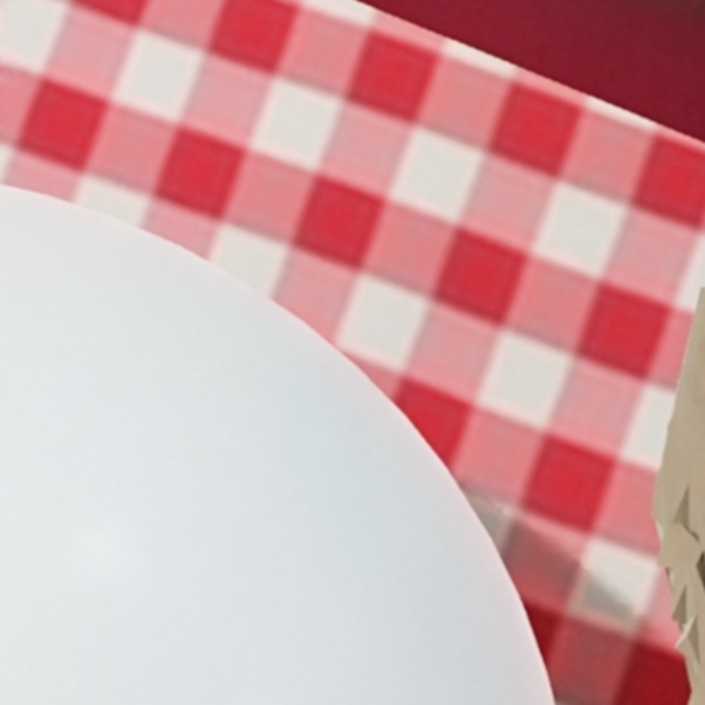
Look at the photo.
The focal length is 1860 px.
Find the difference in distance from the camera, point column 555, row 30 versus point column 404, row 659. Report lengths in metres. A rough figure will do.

0.44 m

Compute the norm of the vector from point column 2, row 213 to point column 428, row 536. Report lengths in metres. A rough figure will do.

0.08 m

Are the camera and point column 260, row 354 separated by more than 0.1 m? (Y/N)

Y

